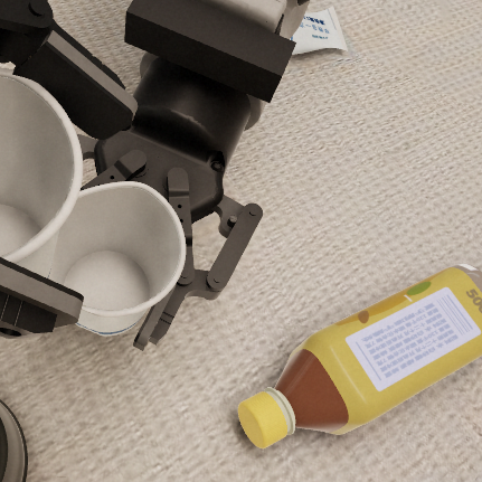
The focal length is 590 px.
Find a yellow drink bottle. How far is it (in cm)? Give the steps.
Position in the image: (418, 343)
Opposite edges: (365, 307), (412, 395)
Size in pixels = sqrt((412 - 365)**2 + (395 - 307)**2) = 100 px
Physical size ~ 6.2 cm
Depth = focal length * physical size / size in pixels = 590 * 6.2 / 100 = 36.6 cm
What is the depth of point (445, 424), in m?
0.42
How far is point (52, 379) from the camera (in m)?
0.39
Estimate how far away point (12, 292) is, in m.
0.15
